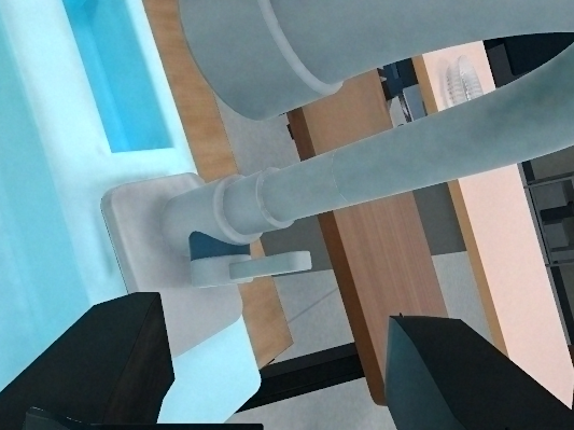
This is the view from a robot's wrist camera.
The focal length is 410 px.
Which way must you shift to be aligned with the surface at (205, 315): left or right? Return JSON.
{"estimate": "left"}

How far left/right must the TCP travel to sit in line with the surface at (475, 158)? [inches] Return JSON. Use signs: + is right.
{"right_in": 1.9}

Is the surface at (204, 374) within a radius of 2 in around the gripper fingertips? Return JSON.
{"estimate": false}

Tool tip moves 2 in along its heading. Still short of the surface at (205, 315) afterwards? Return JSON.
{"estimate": true}

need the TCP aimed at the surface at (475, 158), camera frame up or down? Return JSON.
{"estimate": "up"}

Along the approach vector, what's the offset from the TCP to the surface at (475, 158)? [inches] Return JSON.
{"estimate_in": 0.8}

